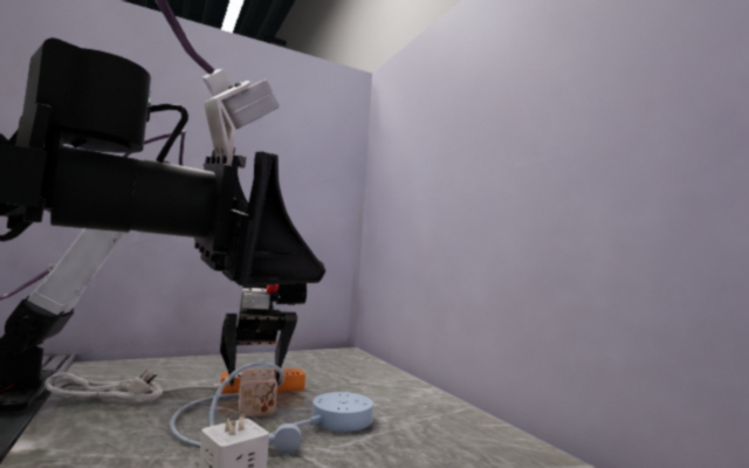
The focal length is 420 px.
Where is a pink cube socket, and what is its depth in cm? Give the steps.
Position in the image: (255, 389)
Endpoints: (258, 372), (258, 415)
Span in pixels = 415 - 372 = 43 px
Physical span ~ 7.0 cm
Distance = focal length * physical span / span in pixels = 420 * 7.0 / 43 = 68.4 cm
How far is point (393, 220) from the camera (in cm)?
115.3
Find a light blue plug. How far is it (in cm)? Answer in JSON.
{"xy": [286, 442], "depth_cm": 56.5}
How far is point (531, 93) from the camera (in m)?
0.743
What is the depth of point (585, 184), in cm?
63.5
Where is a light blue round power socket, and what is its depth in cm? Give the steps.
Position in the image: (357, 412)
Endpoints: (312, 411), (373, 411)
Span in pixels = 373 - 312 = 61 px
Physical span ~ 9.7 cm
Distance = focal length * physical span / span in pixels = 420 * 9.7 / 61 = 66.8 cm
